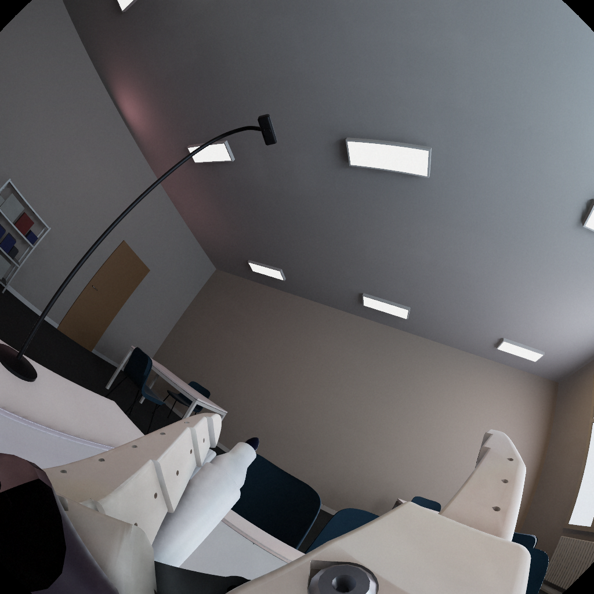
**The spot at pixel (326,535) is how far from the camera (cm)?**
It's roughly 69.3 cm from the lens.

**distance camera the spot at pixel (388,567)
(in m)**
0.013 m from the camera.

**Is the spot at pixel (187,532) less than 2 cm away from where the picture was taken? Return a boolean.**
false

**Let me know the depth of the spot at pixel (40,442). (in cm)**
I'd say 22.3 cm.

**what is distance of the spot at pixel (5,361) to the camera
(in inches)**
Depth: 12.2 in.

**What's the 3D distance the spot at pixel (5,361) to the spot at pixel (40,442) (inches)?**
approx 9.6 in

